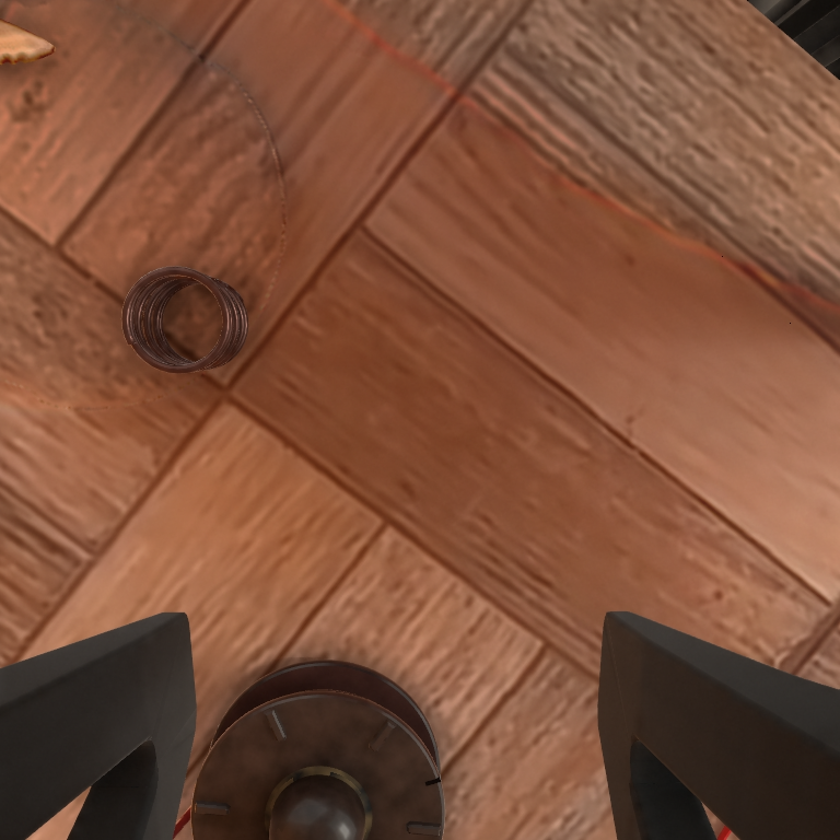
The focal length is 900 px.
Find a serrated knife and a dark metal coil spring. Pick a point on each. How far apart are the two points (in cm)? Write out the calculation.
Serrated knife: pixel (26, 45), depth ≈ 20.0 cm
Dark metal coil spring: pixel (223, 353), depth ≈ 19.6 cm
Offset in the image plane ≈ 8.2 cm
Depth offset = 20.0 − 19.6 = 0.4 cm
Straight-line distance = √(offset in the image plane² + depth offset²) = √(8.2² + 0.4²) = 8.2 cm
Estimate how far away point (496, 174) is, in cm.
21.2
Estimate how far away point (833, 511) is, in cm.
22.2
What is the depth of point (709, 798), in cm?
6.5
